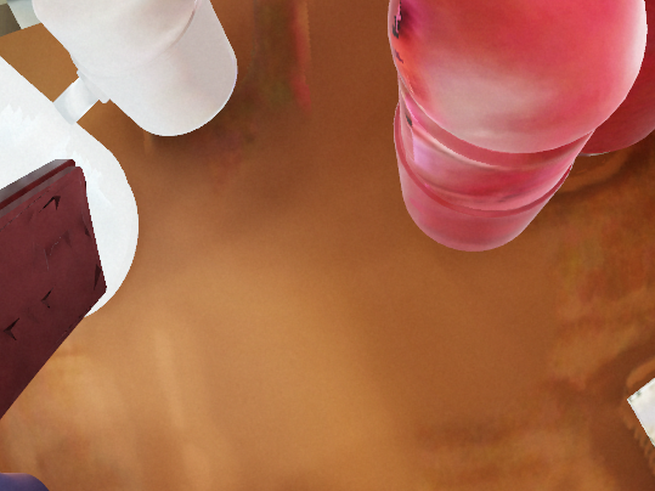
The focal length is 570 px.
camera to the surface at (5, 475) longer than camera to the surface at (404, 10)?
Yes.
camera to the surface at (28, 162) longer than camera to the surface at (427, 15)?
Yes.
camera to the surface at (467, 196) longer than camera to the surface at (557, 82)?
Yes.
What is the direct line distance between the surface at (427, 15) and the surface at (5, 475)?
32.4 cm.
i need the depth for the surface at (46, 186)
7.1 cm.
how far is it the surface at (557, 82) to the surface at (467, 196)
8.0 cm.
